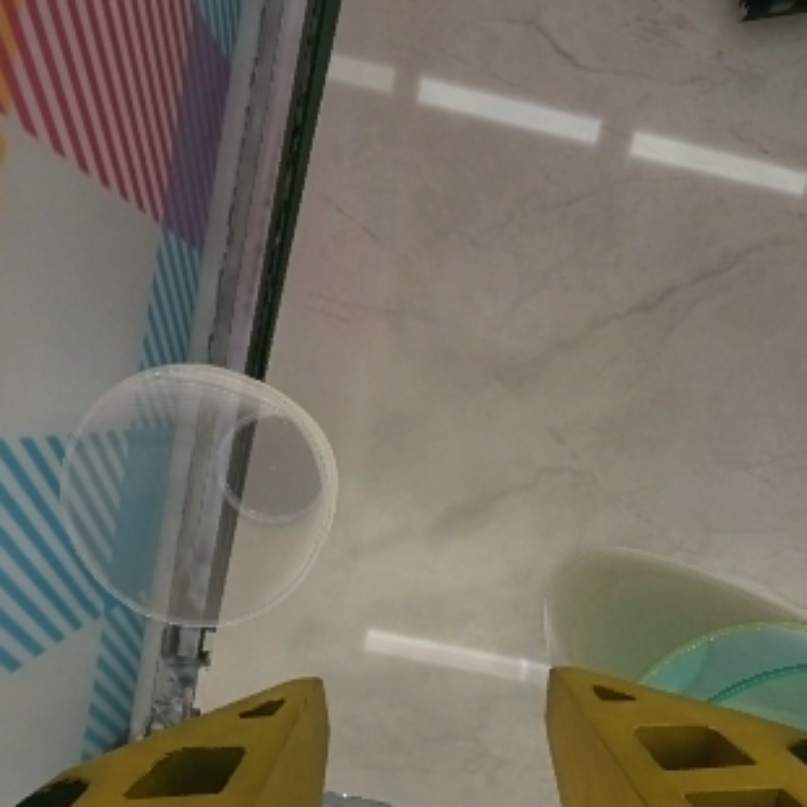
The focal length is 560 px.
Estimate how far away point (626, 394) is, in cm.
23.4
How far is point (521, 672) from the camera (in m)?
0.251
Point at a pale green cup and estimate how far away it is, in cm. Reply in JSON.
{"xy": [618, 592], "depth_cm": 17.1}
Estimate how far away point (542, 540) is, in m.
0.242
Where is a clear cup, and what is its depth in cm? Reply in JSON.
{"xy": [170, 482], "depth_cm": 20.5}
